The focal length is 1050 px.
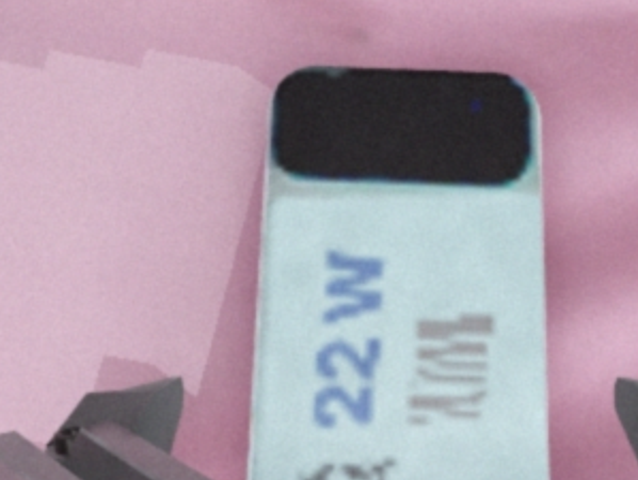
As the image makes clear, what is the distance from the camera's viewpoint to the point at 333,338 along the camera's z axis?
24.1cm

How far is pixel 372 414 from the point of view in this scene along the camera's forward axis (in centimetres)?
23.5

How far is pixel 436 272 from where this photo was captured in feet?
0.81

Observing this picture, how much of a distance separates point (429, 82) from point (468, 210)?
1.38 inches

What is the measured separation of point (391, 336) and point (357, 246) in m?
0.02

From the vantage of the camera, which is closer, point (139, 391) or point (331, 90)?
point (139, 391)

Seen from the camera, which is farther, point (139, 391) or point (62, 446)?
point (139, 391)

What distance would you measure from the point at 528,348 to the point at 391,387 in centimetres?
3.3

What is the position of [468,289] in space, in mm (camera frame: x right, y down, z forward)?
(35, 11, 245)

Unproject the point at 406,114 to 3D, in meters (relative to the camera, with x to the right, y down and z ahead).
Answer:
(0.022, -0.031, 0.261)

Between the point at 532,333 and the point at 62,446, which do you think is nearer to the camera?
the point at 62,446

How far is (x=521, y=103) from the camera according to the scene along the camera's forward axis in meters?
0.26

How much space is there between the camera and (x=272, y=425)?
0.768 feet

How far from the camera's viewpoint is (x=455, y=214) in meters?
0.25

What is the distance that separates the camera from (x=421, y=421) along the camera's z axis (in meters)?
0.23

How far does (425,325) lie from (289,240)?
38 mm

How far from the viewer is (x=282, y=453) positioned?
23.2 cm

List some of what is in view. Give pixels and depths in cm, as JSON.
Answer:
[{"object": "power bank", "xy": [355, 195], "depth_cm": 25.4}]
